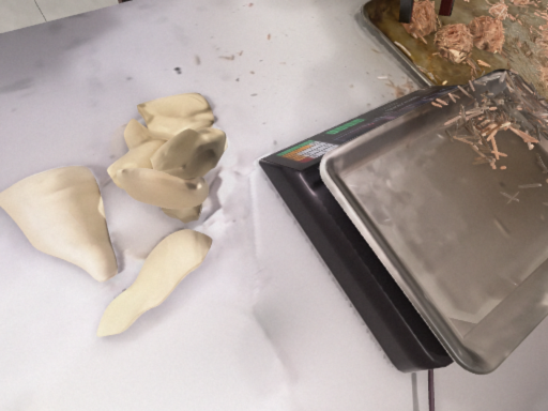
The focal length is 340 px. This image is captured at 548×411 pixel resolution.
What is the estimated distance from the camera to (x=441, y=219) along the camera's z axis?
34.9cm

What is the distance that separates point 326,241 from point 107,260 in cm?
23.5

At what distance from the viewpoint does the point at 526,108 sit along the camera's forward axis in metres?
0.441

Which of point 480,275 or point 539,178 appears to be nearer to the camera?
point 480,275

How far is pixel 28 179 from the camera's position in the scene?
15.02 inches

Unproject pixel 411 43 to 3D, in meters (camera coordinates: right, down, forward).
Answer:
(0.252, -0.297, 0.624)

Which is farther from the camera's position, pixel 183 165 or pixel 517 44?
pixel 517 44

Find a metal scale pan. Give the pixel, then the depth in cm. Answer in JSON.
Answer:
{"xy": [451, 246], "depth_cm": 33.8}

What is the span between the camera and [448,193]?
0.365 meters

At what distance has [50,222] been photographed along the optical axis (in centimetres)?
36.1

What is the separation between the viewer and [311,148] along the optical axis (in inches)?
16.79

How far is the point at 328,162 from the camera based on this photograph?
33.3 cm

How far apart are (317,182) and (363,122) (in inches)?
6.12

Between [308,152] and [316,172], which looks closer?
[316,172]

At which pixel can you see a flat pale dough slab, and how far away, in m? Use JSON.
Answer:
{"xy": [37, 201], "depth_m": 0.367}

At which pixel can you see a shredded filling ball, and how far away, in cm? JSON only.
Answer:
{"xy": [489, 40], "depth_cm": 63.7}

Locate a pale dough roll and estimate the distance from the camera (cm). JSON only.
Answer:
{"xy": [170, 254], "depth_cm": 35.7}

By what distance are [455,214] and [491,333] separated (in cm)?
11.7

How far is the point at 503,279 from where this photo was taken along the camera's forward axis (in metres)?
0.334

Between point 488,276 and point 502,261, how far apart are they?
0.086ft

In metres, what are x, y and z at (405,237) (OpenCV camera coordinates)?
(0.128, 0.031, 0.333)
